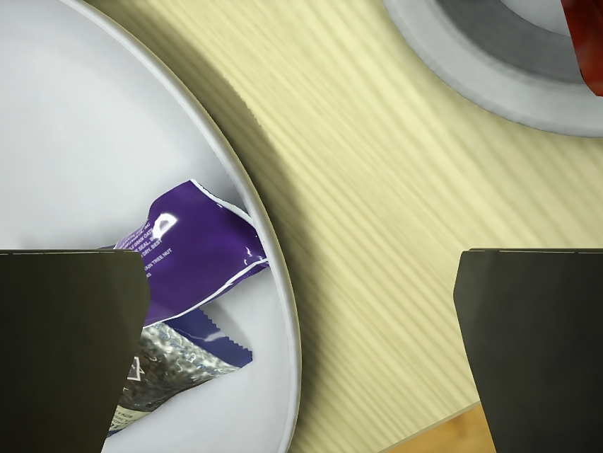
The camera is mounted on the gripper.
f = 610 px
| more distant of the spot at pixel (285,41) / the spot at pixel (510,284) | The spot at pixel (285,41) |
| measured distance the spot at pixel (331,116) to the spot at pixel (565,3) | 10.3 centimetres |
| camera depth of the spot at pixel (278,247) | 20.4 centimetres |
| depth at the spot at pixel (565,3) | 9.5 centimetres |
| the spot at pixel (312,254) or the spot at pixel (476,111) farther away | The spot at pixel (312,254) |
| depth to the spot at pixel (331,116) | 19.3 centimetres |
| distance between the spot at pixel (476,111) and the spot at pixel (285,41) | 6.3 centimetres |
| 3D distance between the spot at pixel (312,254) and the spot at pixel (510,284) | 13.7 centimetres |
